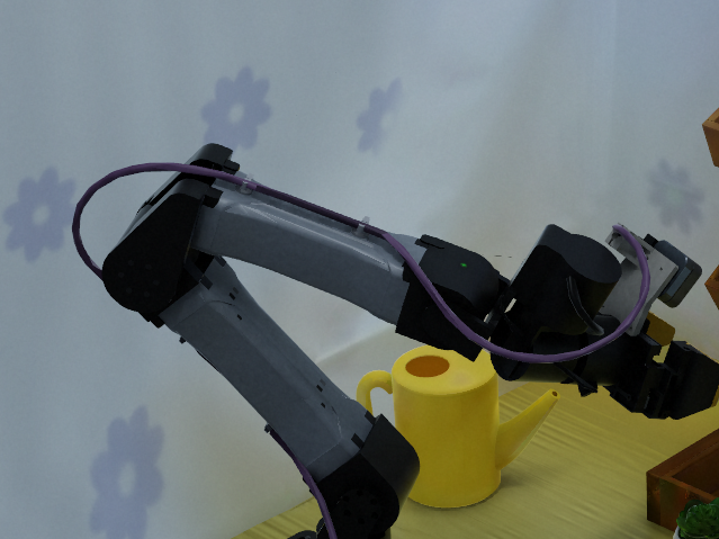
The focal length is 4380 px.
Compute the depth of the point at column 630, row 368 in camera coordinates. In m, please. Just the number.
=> 3.55
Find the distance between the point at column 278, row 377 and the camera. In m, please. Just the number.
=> 3.58
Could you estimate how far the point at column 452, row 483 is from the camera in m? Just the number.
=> 3.82
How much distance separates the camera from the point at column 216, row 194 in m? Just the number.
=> 3.51
